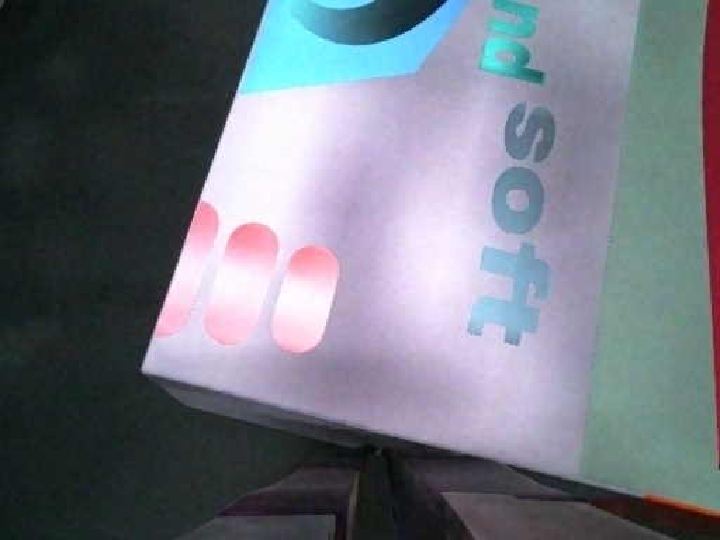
How far away does point x=657, y=307 sit from the point where this was shot? I need it in mm.
approximately 82 mm
Please tell me the depth of point x=297, y=418 as seen from the camera. I need it in mm.
approximately 81 mm
Would point x=639, y=17 be more than 200 mm from the camera in this shot? (yes/no)
no
Distance from camera: which is greater, point x=305, y=189 or point x=94, y=529?
point x=94, y=529
Estimate the camera's range to point x=449, y=411. I need it in mm.
approximately 76 mm
